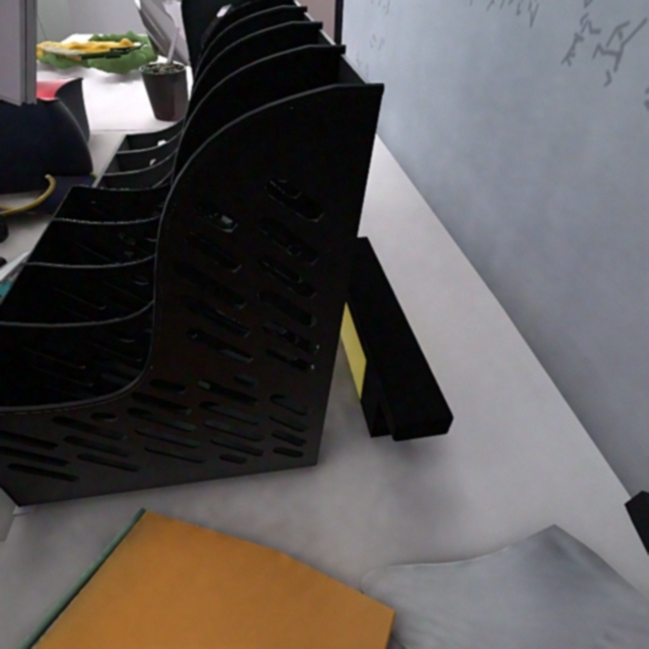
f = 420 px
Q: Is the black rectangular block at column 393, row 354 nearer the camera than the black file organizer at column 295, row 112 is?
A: No
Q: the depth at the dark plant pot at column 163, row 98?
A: 0.999 metres or so.
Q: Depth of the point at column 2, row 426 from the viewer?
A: 0.273 metres, roughly.
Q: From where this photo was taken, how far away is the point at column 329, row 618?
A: Approximately 0.270 metres.
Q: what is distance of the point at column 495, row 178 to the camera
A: About 0.544 metres.
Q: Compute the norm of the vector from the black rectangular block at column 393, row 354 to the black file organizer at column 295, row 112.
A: Around 0.233 metres, point to point.
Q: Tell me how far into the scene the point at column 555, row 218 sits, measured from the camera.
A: Close to 0.443 metres.
